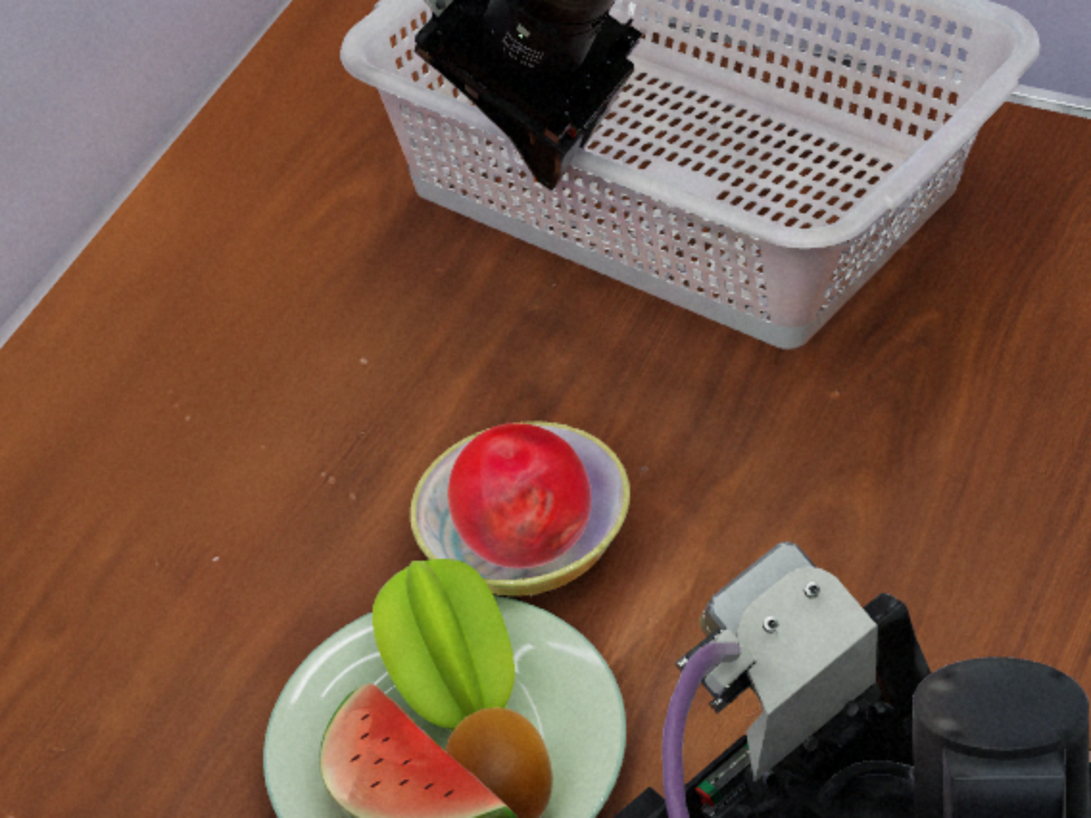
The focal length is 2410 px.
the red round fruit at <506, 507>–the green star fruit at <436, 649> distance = 0.10 metres.
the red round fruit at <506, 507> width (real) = 0.08 metres.
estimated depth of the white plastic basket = 1.29 metres.
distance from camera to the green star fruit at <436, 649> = 1.22 metres.
